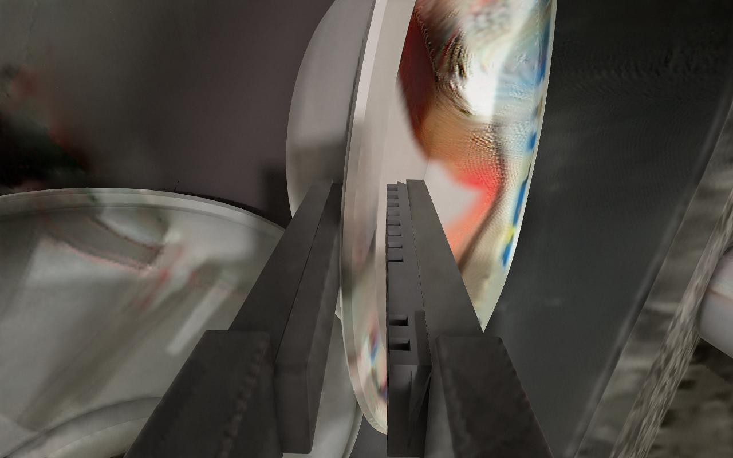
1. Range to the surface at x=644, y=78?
20.4 centimeters
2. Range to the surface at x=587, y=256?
20.9 centimeters
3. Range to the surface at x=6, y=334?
11.1 centimeters
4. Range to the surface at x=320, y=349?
5.3 centimeters
